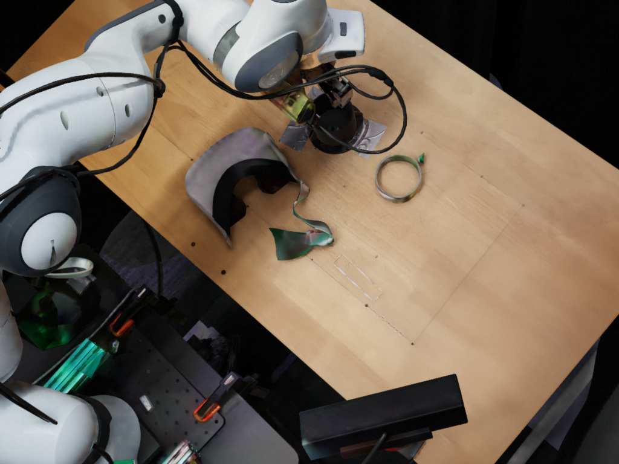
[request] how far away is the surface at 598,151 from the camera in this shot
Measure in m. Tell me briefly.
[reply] Looks like 2.1 m.
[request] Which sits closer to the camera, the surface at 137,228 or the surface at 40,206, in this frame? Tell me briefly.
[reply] the surface at 40,206
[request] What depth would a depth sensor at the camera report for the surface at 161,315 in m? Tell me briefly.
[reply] 1.6 m.
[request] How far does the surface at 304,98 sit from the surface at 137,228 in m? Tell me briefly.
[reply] It comes to 1.4 m.
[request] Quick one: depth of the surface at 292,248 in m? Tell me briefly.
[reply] Its depth is about 1.5 m.
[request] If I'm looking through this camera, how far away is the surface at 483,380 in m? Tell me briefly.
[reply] Its depth is about 1.4 m.
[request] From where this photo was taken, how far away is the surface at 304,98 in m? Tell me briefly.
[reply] I'd estimate 1.2 m.
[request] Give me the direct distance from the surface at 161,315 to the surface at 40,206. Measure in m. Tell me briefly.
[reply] 0.7 m
